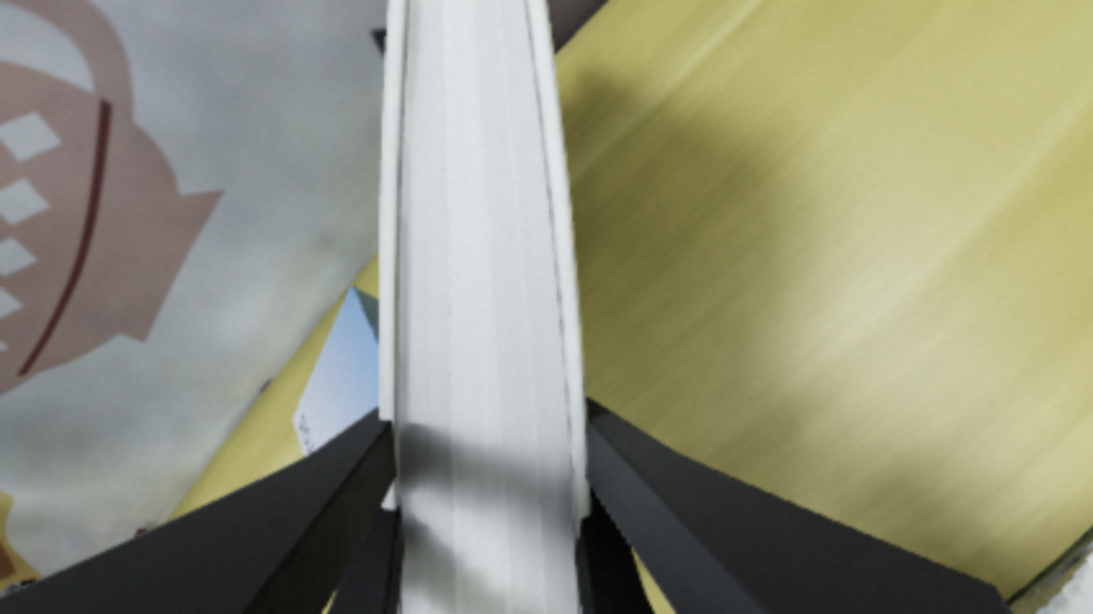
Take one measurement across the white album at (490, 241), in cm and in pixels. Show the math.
Real size ~ 2.5 cm
Endpoints: (379, 246), (574, 239)
Size in pixels = sqrt((574 - 379)**2 + (246 - 239)**2) = 195 px
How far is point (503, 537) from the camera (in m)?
0.090
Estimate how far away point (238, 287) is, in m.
0.323
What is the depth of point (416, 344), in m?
0.080
